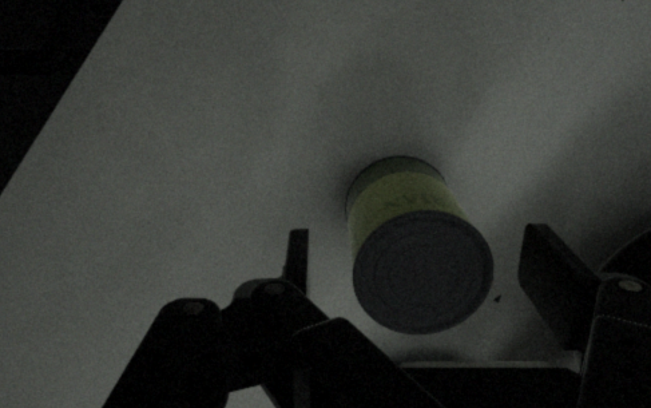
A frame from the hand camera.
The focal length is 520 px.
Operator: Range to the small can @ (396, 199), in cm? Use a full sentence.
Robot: The small can @ (396, 199) is at a depth of 16.9 cm.
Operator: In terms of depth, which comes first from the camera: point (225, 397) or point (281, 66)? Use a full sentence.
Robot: Of point (225, 397) and point (281, 66), nearest the camera position is point (225, 397).
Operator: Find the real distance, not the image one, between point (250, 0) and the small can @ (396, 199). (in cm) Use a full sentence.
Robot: Point (250, 0) and the small can @ (396, 199) sit about 9.1 cm from each other.
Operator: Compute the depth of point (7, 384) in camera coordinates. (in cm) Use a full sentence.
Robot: Point (7, 384) lies at roughly 25.4 cm from the camera.
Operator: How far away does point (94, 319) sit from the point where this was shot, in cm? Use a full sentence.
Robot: Seen from the camera, point (94, 319) lies at a depth of 24.0 cm.
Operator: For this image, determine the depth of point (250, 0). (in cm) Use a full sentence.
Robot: The z-distance from the camera to point (250, 0) is 19.0 cm.
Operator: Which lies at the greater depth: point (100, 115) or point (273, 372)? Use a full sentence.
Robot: Between point (100, 115) and point (273, 372), the object deeper in the scene is point (100, 115).
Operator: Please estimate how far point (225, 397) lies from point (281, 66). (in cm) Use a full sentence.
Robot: Point (225, 397) and point (281, 66) are 12.5 cm apart.
